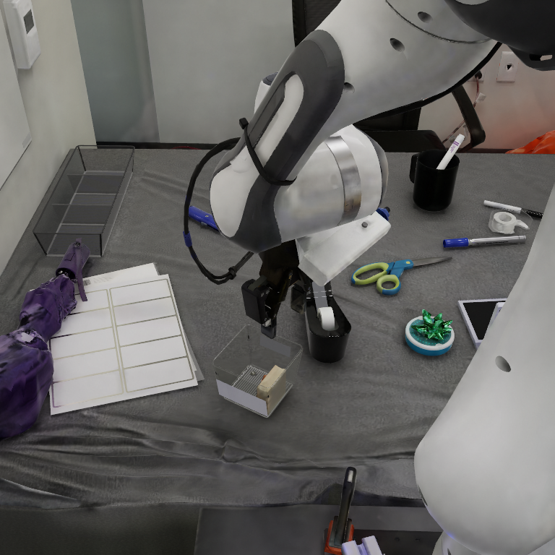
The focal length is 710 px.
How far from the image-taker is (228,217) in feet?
2.19

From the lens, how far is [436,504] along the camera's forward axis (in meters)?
0.46

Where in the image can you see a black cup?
[436,183]

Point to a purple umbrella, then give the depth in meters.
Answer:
[18, 405], 0.982 meters

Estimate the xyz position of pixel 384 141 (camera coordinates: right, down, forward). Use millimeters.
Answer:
(336, -429, 2244)

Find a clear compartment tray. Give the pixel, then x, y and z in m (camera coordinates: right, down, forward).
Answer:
[82,205], at (-0.378, -0.139, 1.377)

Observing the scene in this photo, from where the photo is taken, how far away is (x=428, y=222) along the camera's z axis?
55.80 inches

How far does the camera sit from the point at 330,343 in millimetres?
1071

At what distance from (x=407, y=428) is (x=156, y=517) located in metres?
0.37

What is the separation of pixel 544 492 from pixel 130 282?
0.94 metres

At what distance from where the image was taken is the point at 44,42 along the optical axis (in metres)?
1.47

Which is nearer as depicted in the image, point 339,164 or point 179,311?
point 339,164

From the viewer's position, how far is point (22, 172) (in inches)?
53.99

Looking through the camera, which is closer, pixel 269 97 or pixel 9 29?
pixel 269 97

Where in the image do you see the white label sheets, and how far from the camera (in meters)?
[88, 344], 1.137 meters

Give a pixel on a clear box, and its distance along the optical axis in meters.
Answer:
(247, 353), 1.087 meters

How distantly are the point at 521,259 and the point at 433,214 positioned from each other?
0.20 metres

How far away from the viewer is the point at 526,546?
436 millimetres

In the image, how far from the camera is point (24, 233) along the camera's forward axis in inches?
54.53

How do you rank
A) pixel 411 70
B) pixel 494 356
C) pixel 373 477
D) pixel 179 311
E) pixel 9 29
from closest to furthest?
pixel 494 356 → pixel 411 70 → pixel 373 477 → pixel 179 311 → pixel 9 29

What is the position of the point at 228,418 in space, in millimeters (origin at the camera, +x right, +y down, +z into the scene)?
(-70, 202, 1026)

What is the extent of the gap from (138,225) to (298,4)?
3.381ft

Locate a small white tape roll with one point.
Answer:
(501, 225)
